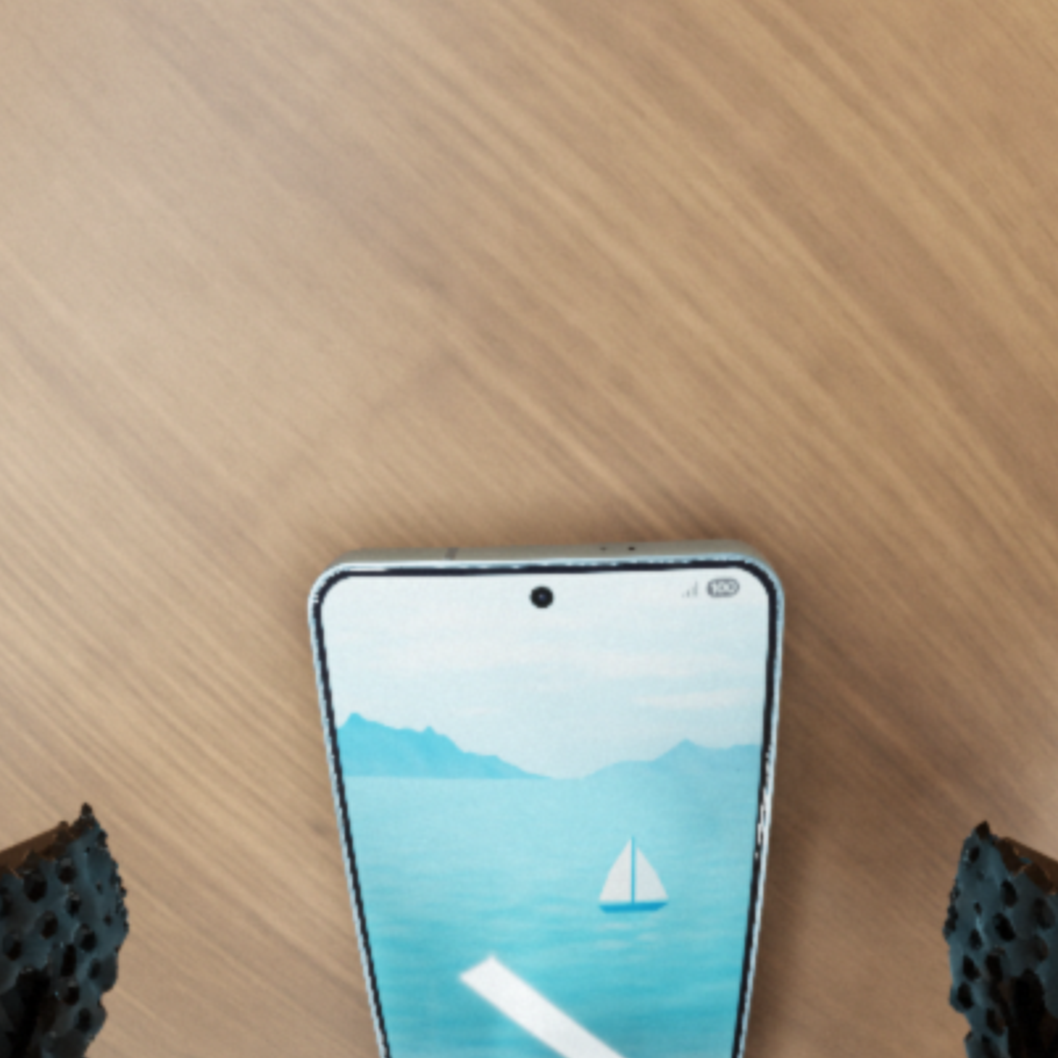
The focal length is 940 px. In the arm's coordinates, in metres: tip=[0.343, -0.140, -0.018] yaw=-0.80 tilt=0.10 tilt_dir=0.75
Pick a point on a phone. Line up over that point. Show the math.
Phone: pixel (559, 872)
Going straight down, the gripper lands at: (537, 701)
Error right in the picture: about 0.004 m
Error up in the picture: about -0.033 m
Picture right, in the arm's axes = (cos(yaw), sin(yaw)) = (cos(-0.80), sin(-0.80)) = (0.697, -0.717)
Picture up, in the arm's axes = (-sin(yaw), cos(yaw)) = (0.717, 0.697)
Move = error right * picture right + error up * picture up = 0.004 * (0.697, -0.717) + (-0.033) * (0.717, 0.697) = (-0.021, -0.026) m
Target = tip + move = (0.343, -0.140) + (-0.021, -0.026) = (0.322, -0.166) m
Distance to move = sqrt((-0.021)^2 + (-0.026)^2) = 0.033 m
Lined up before moving (within 0.02 m)? 0.033 >= 0.02, so no
